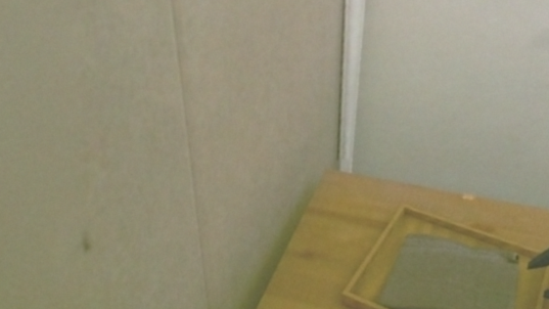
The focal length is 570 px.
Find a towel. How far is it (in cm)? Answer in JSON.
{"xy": [466, 298], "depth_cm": 86.3}
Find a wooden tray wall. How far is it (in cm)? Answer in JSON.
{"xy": [373, 251], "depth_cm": 99.9}
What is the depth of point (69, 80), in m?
0.445
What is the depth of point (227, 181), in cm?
83.5
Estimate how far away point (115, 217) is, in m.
0.540
